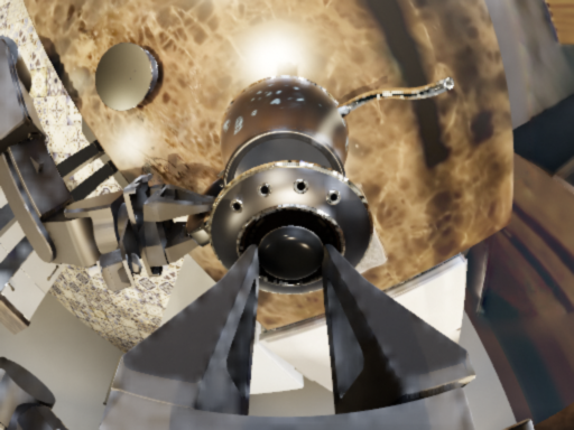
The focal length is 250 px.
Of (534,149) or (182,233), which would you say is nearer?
(182,233)

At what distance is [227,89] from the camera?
0.292 meters

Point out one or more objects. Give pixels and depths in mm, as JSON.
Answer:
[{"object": "round metallic lid", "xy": [120, 89], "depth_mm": 241}]

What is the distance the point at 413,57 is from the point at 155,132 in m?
0.375

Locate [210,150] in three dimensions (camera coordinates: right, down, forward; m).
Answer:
(-0.107, -0.090, 0.336)

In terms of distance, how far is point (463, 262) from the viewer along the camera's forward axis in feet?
2.304

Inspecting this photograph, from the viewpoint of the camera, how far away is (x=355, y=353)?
8.5 centimetres

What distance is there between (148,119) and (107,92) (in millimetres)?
75

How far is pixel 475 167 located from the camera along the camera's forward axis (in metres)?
0.357

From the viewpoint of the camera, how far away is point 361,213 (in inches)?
4.20

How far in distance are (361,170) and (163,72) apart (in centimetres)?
31.4

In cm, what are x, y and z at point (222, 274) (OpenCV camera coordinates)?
(-12.3, 11.5, 46.6)

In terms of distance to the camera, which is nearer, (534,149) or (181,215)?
(181,215)

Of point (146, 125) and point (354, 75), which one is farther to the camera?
point (146, 125)

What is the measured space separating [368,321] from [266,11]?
333 mm

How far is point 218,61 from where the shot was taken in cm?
27.1

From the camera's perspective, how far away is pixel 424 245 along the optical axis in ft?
1.467

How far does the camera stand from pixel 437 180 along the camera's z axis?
0.371m
